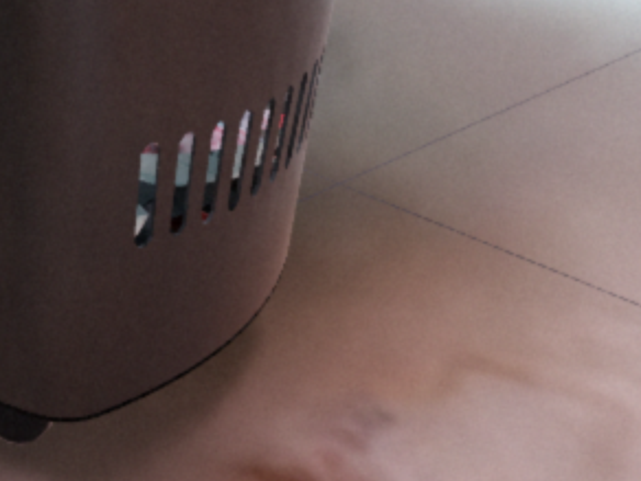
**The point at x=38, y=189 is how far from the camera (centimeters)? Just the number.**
80

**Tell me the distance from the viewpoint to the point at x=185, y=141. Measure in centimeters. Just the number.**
87

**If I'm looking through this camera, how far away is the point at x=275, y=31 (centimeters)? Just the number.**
85

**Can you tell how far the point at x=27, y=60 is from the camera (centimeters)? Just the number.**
77

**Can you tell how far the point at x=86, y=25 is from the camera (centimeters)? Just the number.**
76

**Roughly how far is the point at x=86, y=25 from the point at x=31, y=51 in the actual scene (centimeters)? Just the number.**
3

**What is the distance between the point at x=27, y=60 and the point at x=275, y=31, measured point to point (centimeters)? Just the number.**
14

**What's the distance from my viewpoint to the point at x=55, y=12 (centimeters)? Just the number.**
75

